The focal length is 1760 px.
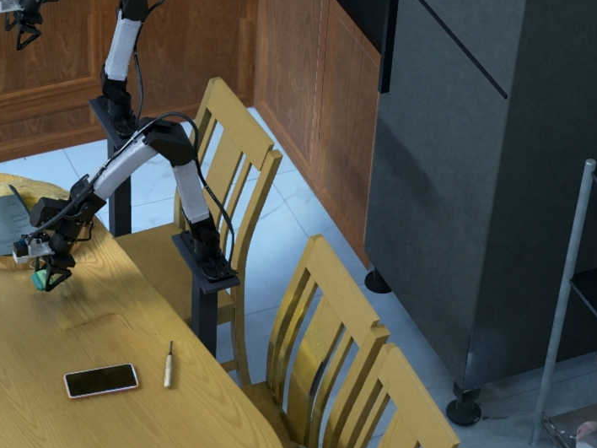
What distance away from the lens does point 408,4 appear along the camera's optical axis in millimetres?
4766

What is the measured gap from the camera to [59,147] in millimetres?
5962

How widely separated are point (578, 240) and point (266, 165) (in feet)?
2.71

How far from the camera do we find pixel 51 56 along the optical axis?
225.21 inches

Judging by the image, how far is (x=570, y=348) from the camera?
511.7 centimetres

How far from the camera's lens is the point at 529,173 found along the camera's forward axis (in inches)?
179.76

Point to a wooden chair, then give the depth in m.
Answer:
(215, 98), 4.754 m

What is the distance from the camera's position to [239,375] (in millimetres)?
5002

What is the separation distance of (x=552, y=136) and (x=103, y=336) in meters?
1.26

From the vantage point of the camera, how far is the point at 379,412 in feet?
13.25

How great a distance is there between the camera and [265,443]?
3.96m

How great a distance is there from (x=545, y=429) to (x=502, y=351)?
0.811ft

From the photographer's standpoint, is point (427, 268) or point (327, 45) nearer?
point (427, 268)

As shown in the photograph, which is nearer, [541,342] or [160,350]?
[160,350]

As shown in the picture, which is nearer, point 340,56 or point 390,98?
point 390,98

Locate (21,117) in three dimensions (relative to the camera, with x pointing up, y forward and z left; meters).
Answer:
(0.351, 5.818, 0.914)

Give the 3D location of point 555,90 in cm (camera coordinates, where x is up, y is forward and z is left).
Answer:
(33.3, 441.4, -64.2)

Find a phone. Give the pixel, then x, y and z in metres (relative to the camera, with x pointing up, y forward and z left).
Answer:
(126, 379), at (-0.359, 4.081, 0.399)

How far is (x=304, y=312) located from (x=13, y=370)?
72.8 cm
